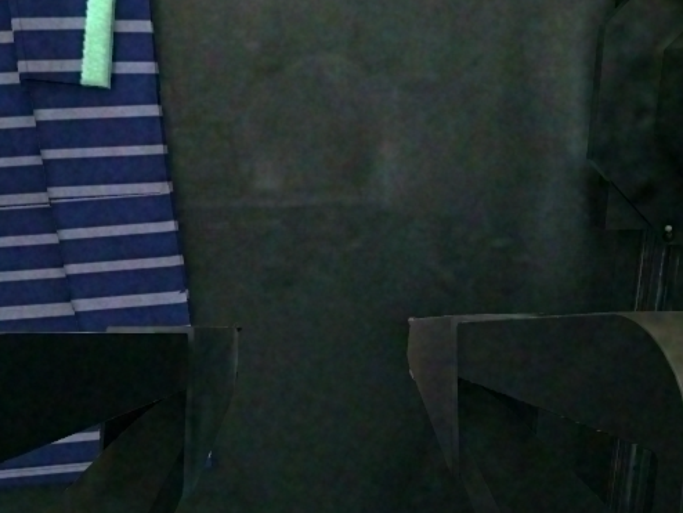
Input: Under 60 centimetres from the camera, point <55, 78>?
[A] No
[B] Yes
Output: B
Input: please estimate depth for point <3, 28>
[A] 51.8 centimetres
[B] 112.4 centimetres
[C] 35.1 centimetres
[D] 76.3 centimetres
Output: C
Input: From where this photo was taken, how far away is point <129, 123>?
[A] 10.0 centimetres
[B] 36.7 centimetres
[C] 70.3 centimetres
[D] 19.1 centimetres
Output: B
Input: Estimate the distance from the camera to point <515, 7>.
[A] 36.5 centimetres
[B] 86.9 centimetres
[C] 56.3 centimetres
Output: A
Input: How far is it from point <362, 271> over to point <515, 7>?
[A] 20.9 centimetres
[B] 8.3 centimetres
[C] 33.4 centimetres
[D] 13.1 centimetres
Output: A
Input: I need to know which of point <54, 400> and point <362, 271> is farther from the camera.
[A] point <54, 400>
[B] point <362, 271>
Output: B
Input: Please tell me the depth of point <631, 26> as seen from the camera.
[A] 23.0 centimetres
[B] 34.0 centimetres
Output: B
